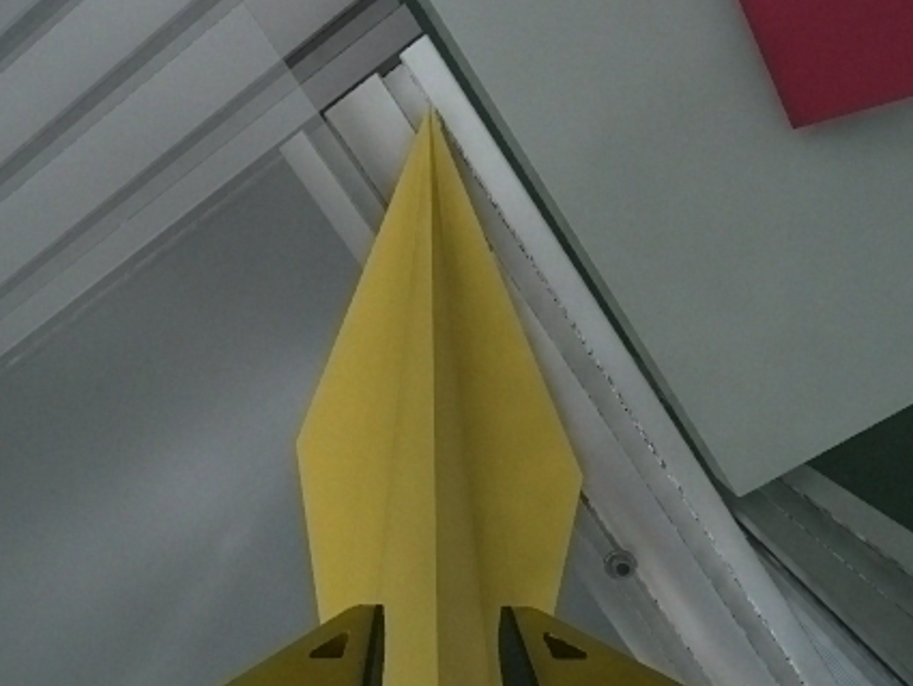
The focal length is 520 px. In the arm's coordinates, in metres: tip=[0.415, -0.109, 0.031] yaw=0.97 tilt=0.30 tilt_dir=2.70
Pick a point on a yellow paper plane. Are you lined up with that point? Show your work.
Yellow paper plane: at (432, 396)
Spot straight below the gripper: (441, 486)
Error right in the image ≈ -0.003 m
Error up in the image ≈ 0.027 m
Image right, in the arm's axes = (cos(yaw), sin(yaw)) = (cos(0.97), sin(0.97)) = (0.565, 0.825)
Image up, in the arm's axes = (-sin(yaw), cos(yaw)) = (-0.825, 0.565)
Move = error right × image right + error up × image up = -0.003 × (0.565, 0.825) + 0.027 × (-0.825, 0.565) = (-0.024, 0.013) m
Target = tip + move = (0.415, -0.109) + (-0.024, 0.013) = (0.391, -0.096) m
Distance to move = √((-0.024)² + 0.013²) = 0.027 m
Lined up (within 0.02 m)? 0.027 ≥ 0.02, so no
